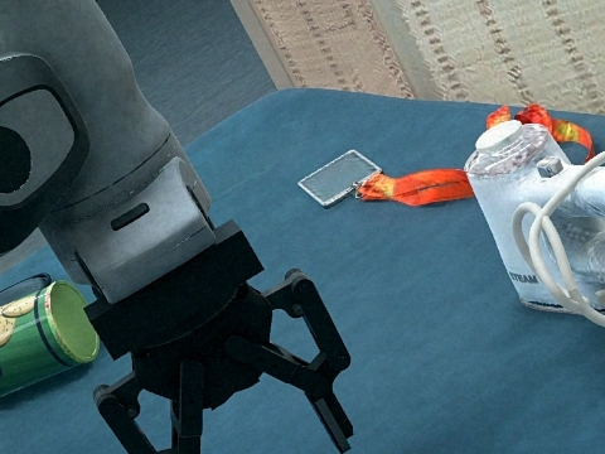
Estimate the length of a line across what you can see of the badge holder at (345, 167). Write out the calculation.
Physical size ≈ 5.6 cm
Edges: (313, 199), (372, 163)
Apparent size = √((372 − 313)² + (199 − 163)²) = 69 px
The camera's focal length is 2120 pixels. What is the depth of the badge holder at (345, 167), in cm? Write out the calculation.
Distance from the camera = focal length × physical size / apparent size = 2120 × 5.6 / 69 = 172.1 cm
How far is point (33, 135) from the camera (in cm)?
104.1
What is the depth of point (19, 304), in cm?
161.5
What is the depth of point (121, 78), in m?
1.102
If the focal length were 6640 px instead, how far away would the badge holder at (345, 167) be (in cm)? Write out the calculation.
Distance from the camera = focal length × physical size / apparent size = 6640 × 5.6 / 69 = 538.9 cm
